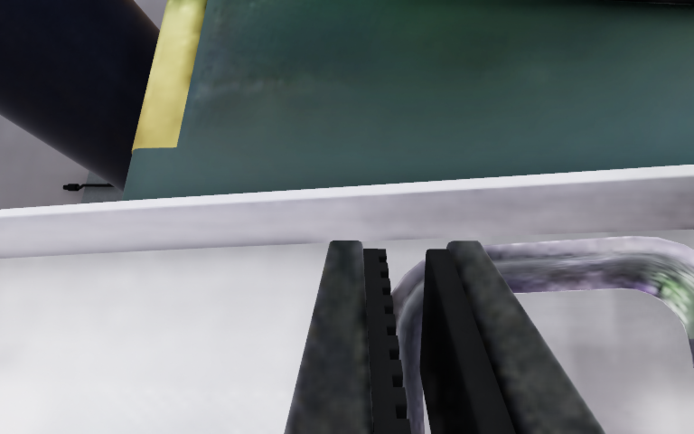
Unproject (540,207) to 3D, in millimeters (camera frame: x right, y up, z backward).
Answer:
(32, 2, -100)

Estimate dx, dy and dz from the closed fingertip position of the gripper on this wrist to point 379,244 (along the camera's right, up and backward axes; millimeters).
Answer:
(-2, 9, -37)

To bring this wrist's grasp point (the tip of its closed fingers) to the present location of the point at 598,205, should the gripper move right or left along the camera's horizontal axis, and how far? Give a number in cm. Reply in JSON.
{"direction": "right", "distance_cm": 3.2}

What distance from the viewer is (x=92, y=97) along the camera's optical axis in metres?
0.585

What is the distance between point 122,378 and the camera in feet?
0.414

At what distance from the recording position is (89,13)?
541 millimetres

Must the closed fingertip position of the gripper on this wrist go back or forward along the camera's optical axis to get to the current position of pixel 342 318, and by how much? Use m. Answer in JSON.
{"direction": "back", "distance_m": 0.021}

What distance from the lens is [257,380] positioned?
11.8 cm

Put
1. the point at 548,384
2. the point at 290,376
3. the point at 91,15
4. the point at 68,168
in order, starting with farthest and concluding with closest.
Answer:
the point at 68,168
the point at 91,15
the point at 290,376
the point at 548,384

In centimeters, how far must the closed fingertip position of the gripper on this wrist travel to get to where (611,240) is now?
3.1

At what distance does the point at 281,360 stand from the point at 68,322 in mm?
51

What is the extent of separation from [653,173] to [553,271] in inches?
0.79

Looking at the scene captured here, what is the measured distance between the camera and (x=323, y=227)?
115mm

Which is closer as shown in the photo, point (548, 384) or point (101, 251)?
point (548, 384)

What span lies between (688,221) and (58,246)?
0.411 feet

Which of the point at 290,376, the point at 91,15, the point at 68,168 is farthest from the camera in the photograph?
the point at 68,168

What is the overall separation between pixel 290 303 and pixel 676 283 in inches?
2.69

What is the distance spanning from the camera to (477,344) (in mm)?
61

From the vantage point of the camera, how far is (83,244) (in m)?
0.133

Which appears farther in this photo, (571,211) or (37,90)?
(37,90)

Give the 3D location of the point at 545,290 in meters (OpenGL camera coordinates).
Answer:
(0.031, -0.011, -0.095)

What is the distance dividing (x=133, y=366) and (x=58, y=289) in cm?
2.8

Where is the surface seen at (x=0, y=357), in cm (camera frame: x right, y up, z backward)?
(-7.7, -3.1, -13.6)

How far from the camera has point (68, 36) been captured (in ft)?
1.735

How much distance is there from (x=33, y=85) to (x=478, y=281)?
56.6 centimetres

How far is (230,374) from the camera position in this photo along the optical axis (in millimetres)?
120

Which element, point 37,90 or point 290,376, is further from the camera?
point 37,90
